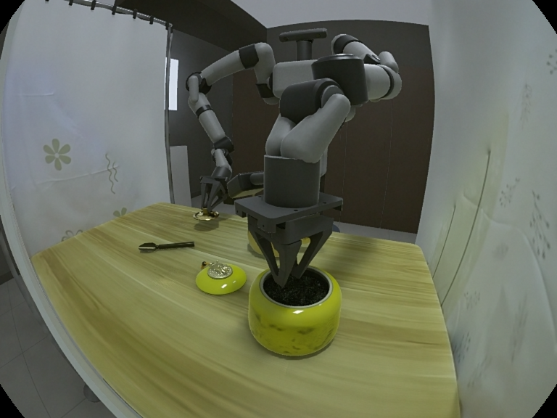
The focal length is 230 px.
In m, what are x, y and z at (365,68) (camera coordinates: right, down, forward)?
(0.115, -0.185, 0.244)

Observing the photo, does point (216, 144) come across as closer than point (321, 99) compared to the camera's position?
No

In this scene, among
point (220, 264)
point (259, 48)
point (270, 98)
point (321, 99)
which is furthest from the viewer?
point (270, 98)

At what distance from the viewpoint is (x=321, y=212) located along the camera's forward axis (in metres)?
1.011

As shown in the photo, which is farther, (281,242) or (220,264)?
(220,264)

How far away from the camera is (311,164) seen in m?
0.199

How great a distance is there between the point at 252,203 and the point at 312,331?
161 mm

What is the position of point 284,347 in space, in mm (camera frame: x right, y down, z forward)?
(8, 169, 241)

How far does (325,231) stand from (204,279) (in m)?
0.265

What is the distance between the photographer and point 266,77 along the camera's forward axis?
28.70 inches

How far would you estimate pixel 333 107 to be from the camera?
0.186m

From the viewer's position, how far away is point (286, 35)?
2.134ft

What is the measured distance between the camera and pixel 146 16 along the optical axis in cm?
58.0

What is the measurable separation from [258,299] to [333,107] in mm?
226

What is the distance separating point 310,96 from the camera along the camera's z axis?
186 mm

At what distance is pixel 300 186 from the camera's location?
20.2 cm
